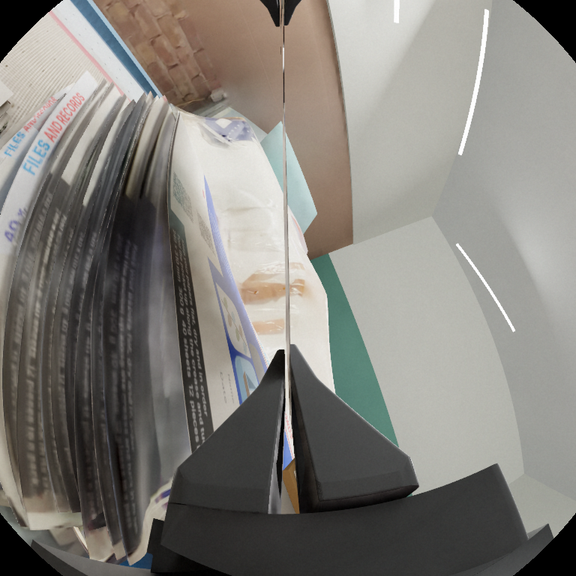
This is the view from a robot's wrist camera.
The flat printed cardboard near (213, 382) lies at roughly 6.4 inches from the camera.
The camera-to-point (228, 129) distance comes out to 29.2 inches.
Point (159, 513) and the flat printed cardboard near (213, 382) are 4.9 inches apart.
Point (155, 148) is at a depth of 9.1 inches.
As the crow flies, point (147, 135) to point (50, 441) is 11.4 inches.
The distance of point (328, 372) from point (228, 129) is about 32.4 inches.
